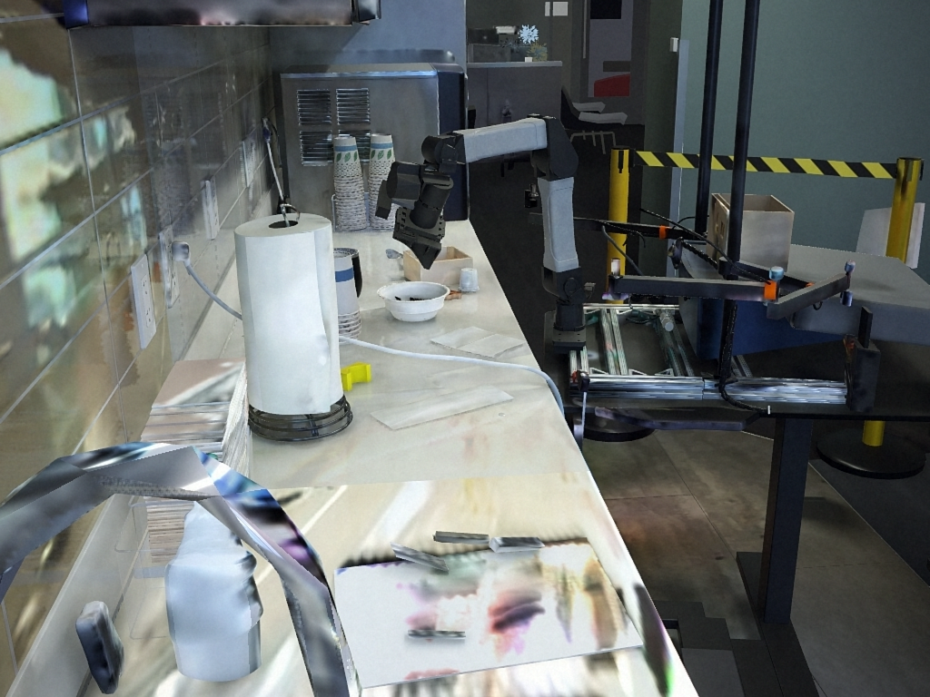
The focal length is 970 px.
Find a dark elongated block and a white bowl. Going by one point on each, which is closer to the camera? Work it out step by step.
Dark elongated block: at (105, 643), depth ≈ 93.4 cm
White bowl: at (419, 312), depth ≈ 202.5 cm
Comparison: 93.4 < 202.5
Closer to the camera: dark elongated block
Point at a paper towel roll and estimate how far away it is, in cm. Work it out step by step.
Pixel: (272, 281)
Edges: (241, 317), (337, 311)
Span in the image = √((337 - 241)² + (317 - 311)²) = 96 px
True span ≈ 14.4 cm
Distance = focal length × true span / span in the image = 970 × 14.4 / 96 = 145.5 cm
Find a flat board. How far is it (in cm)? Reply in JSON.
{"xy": [390, 641], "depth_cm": 101.7}
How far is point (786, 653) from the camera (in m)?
2.17
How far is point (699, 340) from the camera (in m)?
1.93
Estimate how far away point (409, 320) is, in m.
2.05
